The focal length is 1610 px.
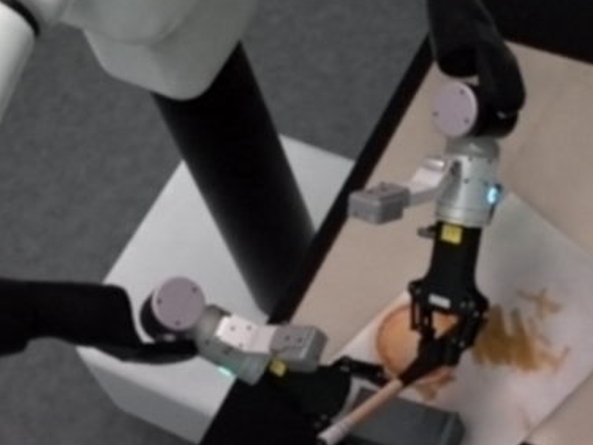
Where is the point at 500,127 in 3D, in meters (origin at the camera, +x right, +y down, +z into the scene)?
(0.209, -0.097, 1.639)

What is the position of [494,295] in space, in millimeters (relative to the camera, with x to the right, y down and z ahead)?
(227, 84, 1847)

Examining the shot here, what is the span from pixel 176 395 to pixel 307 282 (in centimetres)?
57.8

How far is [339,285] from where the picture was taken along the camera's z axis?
1.91m

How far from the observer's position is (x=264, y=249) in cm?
226.5

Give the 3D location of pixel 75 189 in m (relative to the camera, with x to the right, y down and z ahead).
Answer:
(-0.412, -0.062, 3.015)

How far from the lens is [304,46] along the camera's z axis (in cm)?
305.2

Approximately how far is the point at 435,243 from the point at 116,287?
33.7 centimetres

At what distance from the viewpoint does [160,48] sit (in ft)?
5.90

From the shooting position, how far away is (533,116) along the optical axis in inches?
77.08

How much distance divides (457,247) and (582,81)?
41.3cm

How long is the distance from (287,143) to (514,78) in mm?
1026

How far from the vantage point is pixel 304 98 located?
2990 mm

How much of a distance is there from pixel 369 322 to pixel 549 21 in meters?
0.47

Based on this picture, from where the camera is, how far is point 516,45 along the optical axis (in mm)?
2018

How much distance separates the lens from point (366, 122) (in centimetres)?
292.8

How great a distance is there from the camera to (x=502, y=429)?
176.1 cm
